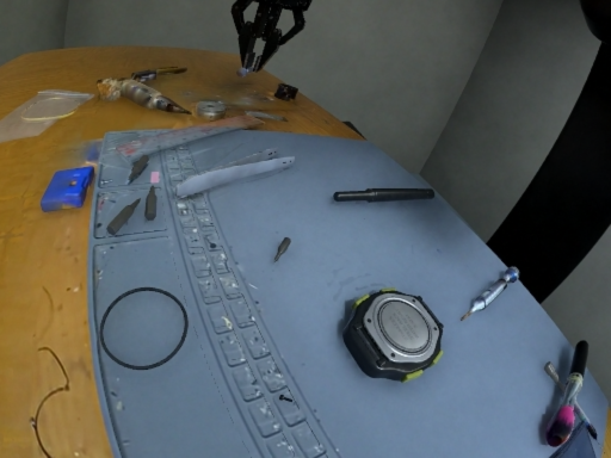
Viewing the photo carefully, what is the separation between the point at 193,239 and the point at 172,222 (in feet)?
0.049

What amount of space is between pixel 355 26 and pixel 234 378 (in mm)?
2155

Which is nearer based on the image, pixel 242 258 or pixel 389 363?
pixel 389 363

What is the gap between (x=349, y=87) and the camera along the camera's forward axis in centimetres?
195.2

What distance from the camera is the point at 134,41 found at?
1.200 m

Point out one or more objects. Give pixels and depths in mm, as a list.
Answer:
- plastic ruler (208, 129): 210 mm
- clear zip bag (37, 111): 158 mm
- small blue block (68, 184): 110 mm
- tweezers (228, 171): 160 mm
- round metal disc (209, 107): 237 mm
- watch component (417, 332): 105 mm

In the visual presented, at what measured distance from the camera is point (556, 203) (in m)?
0.325

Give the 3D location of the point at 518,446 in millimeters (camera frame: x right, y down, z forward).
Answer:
(102, 104, 78)

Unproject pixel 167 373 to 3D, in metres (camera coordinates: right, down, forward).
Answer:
(-0.044, 0.047, 0.075)

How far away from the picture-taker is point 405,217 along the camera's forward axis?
0.204 metres

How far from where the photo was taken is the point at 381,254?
159mm

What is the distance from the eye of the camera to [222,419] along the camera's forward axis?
0.070 meters

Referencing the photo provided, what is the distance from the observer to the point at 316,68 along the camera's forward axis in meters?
1.767

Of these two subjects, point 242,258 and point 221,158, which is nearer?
point 242,258

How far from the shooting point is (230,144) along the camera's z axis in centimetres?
20.6

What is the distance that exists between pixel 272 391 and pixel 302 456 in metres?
0.024

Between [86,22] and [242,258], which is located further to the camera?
[86,22]

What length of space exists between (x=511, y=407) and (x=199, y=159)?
0.780 ft
